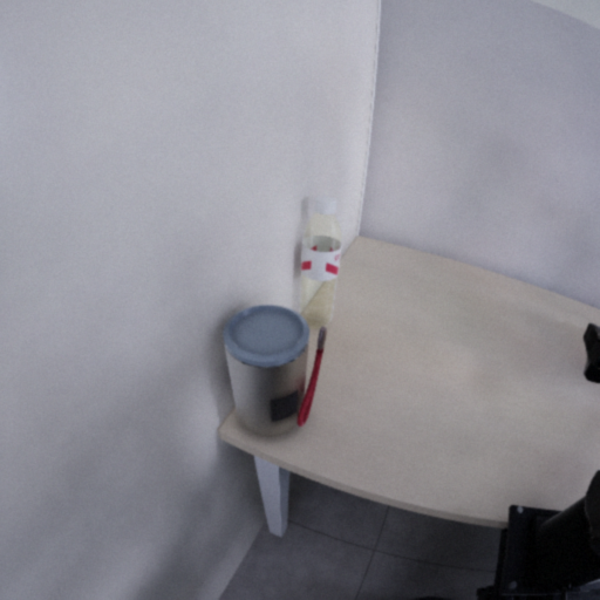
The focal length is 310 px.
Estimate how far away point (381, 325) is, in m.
0.55
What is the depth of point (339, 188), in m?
0.59
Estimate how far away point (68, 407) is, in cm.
15.1
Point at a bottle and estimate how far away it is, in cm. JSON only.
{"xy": [318, 238], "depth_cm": 42.9}
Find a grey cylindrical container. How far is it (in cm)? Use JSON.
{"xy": [278, 408], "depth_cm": 31.6}
